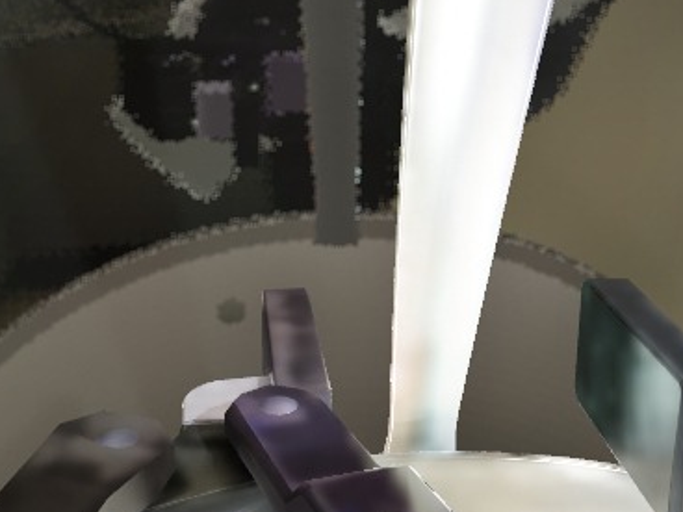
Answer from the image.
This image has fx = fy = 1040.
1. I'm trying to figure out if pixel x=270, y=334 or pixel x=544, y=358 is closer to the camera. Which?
Pixel x=270, y=334
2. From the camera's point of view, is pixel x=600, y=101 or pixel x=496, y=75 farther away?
Pixel x=600, y=101
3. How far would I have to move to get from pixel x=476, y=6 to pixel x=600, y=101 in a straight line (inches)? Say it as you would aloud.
Four inches
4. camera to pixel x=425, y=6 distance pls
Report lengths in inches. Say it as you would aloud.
Five inches
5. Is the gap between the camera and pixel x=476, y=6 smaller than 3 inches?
No
